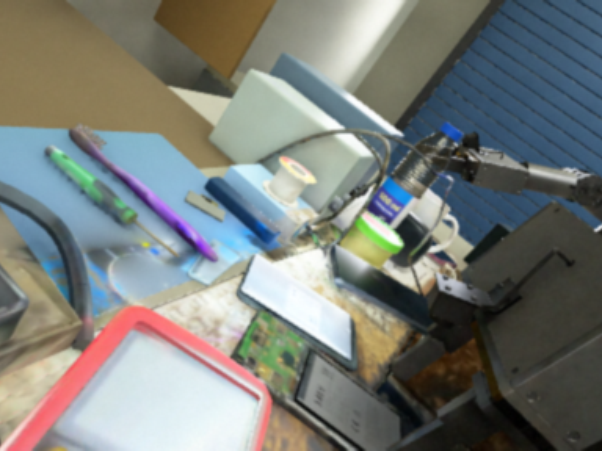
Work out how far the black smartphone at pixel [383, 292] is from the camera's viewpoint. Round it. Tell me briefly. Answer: 52cm or so.
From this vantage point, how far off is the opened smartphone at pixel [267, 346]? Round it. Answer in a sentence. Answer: Its depth is about 32cm.
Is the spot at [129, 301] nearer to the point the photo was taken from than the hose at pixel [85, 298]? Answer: no
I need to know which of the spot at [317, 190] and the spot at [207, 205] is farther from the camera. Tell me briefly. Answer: Looks like the spot at [317, 190].
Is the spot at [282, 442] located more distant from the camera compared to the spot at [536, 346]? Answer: yes
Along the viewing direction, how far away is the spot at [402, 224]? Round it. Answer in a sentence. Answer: It's roughly 67cm from the lens.
